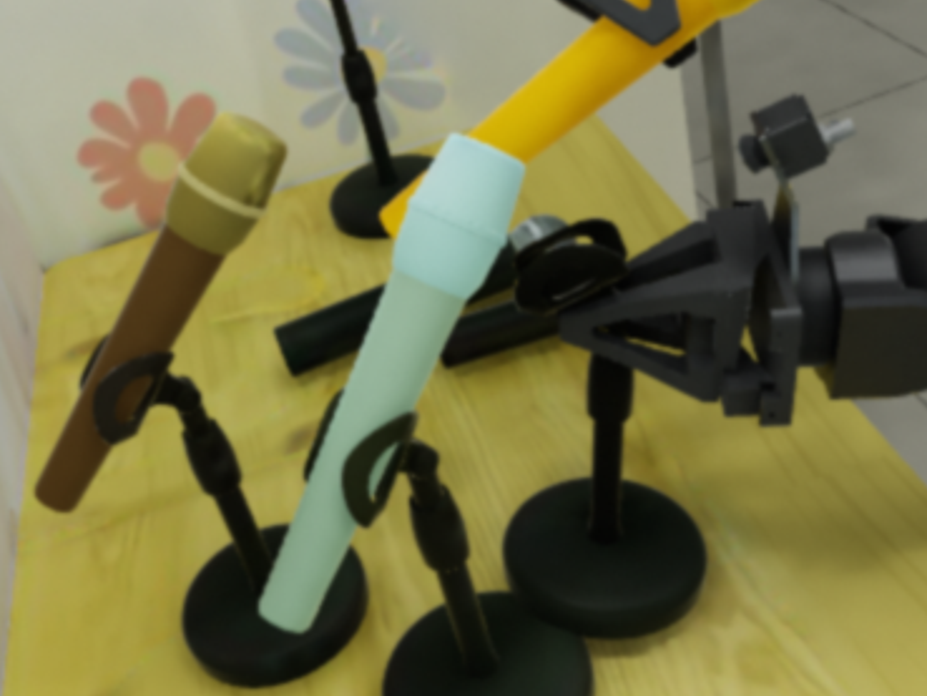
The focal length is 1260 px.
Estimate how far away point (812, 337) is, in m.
0.57
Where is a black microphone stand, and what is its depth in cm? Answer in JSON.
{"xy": [631, 559], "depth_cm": 66.0}
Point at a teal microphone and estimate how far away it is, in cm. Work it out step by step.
Location: (455, 239)
Endpoints: (258, 609), (495, 148)
Span in pixels = √((495 - 258)² + (609 - 148)²) = 518 px
Actual span ≈ 21.7 cm
Distance = focal length × actual span / span in pixels = 1260 × 21.7 / 518 = 52.8 cm
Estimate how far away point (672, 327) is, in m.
0.62
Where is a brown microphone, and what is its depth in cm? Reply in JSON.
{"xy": [222, 189], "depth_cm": 57.3}
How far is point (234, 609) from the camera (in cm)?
71.2
